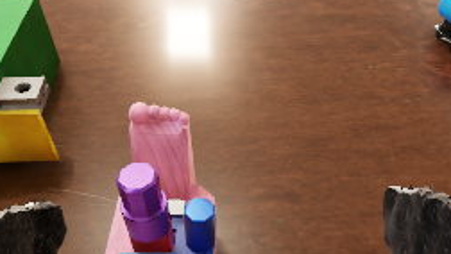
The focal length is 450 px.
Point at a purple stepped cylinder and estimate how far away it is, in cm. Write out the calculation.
Location: (149, 201)
Opposite edges: (120, 209), (164, 195)
Apparent size = sqrt((164 - 120)**2 + (209 - 195)**2) = 46 px
Real size ~ 1.8 cm
Distance = focal length * real size / apparent size = 450 * 1.8 / 46 = 17.6 cm
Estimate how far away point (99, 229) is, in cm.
24.7
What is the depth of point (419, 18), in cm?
39.3
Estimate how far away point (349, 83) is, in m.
0.333
